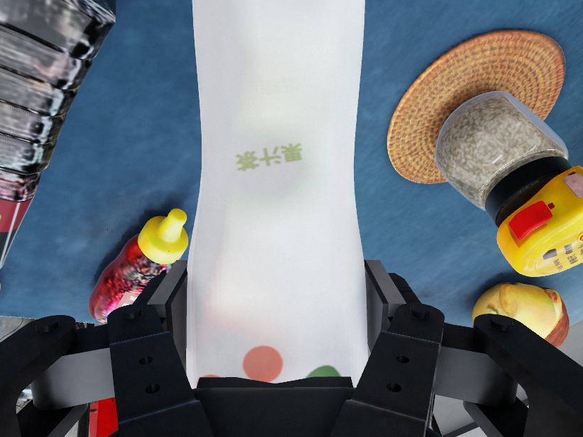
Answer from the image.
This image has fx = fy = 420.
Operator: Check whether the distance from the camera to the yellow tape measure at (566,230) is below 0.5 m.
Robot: Yes.
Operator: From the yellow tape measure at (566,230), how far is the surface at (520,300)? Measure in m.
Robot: 0.39 m.
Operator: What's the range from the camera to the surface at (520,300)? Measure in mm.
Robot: 607 mm.
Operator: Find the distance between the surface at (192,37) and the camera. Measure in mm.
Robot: 266 mm.
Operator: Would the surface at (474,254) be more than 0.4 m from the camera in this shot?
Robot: Yes.
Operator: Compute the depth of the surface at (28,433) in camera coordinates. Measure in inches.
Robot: 4 in.
